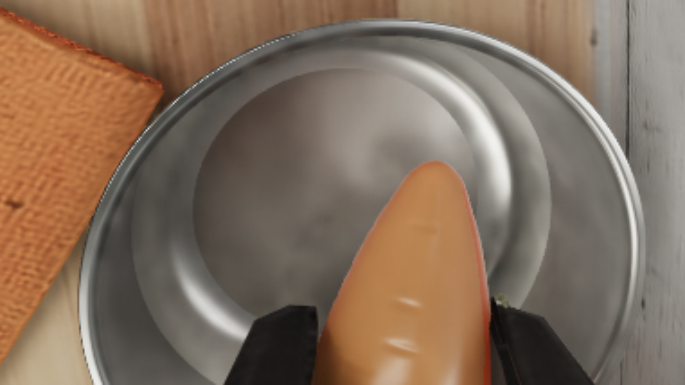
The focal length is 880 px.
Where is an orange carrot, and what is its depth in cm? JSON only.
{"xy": [389, 326], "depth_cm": 14.7}
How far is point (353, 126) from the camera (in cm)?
22.1
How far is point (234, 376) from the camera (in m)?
0.140
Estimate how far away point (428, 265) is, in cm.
14.8
